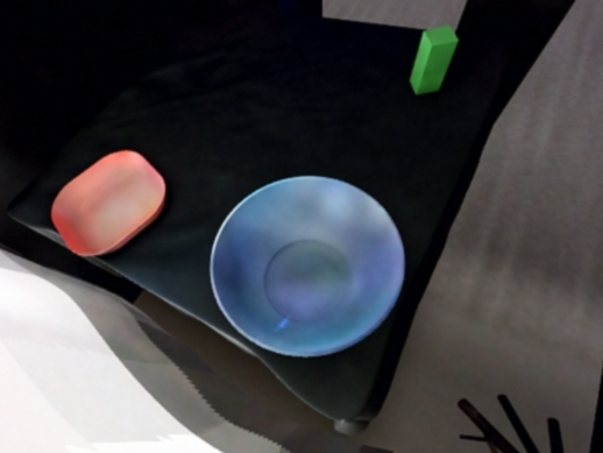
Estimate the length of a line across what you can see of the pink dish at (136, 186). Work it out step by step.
Physical size ≈ 13.4 cm
Opposite edges: (63, 238), (154, 170)
Apparent size = √((154 − 63)² + (238 − 170)²) = 114 px
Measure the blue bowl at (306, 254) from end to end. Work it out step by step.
Physical size ≈ 15.1 cm
Opposite edges: (210, 266), (405, 266)
Apparent size = 405 − 210 = 195 px
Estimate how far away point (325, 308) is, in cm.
26.6
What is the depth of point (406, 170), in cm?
32.0
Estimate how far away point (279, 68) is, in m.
0.428
